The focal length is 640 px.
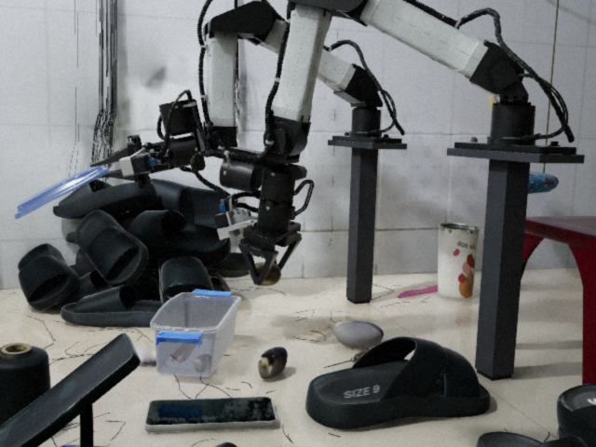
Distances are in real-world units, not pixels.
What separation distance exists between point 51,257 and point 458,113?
1074 millimetres

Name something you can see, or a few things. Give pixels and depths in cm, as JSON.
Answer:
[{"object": "black slide", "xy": [113, 247], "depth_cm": 129.6}, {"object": "smartphone", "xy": [210, 417], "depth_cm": 83.2}, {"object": "blue box lid", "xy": [58, 191], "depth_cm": 119.7}, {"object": "black slipper", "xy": [419, 390], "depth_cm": 87.0}]

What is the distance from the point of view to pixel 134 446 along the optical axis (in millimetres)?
774

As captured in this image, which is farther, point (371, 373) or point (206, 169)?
point (206, 169)

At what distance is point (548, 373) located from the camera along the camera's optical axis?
104.4 centimetres

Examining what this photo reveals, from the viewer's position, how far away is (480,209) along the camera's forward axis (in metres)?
1.77

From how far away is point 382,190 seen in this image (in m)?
1.69

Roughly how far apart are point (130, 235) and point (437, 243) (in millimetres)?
837

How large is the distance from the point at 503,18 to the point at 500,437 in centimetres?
128.2

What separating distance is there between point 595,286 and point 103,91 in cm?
109.9

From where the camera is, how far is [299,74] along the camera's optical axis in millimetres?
1041

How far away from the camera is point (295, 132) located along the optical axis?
1046mm

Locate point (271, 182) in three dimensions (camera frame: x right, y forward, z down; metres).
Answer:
(-0.044, 1.074, -0.069)

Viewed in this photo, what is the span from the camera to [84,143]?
4.847ft

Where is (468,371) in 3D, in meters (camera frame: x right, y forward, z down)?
(0.241, 0.909, 0.208)

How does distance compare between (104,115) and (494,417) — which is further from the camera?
(104,115)

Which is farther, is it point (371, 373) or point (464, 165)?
point (464, 165)

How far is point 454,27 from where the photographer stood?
38.36 inches
